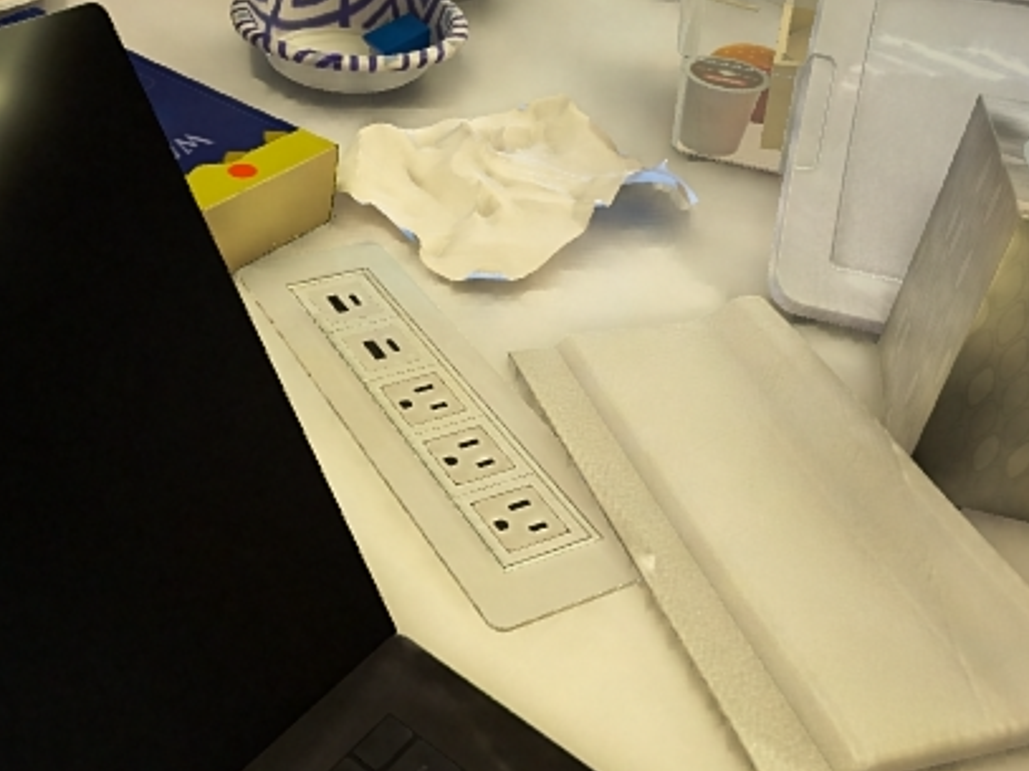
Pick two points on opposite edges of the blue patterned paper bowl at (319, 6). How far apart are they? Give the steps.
Real size ≈ 14.3 cm
Edge pixels: (237, 32), (467, 32)
Size in pixels = 467 - 237 = 230 px
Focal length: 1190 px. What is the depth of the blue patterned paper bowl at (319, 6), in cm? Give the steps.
Distance from the camera = focal length * real size / size in pixels = 1190 * 14.3 / 230 = 74.0 cm
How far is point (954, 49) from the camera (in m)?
0.589
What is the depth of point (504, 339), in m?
0.545
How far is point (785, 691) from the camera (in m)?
0.388
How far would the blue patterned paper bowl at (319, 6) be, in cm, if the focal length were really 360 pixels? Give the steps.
Distance from the camera = focal length * real size / size in pixels = 360 * 14.3 / 230 = 22.4 cm
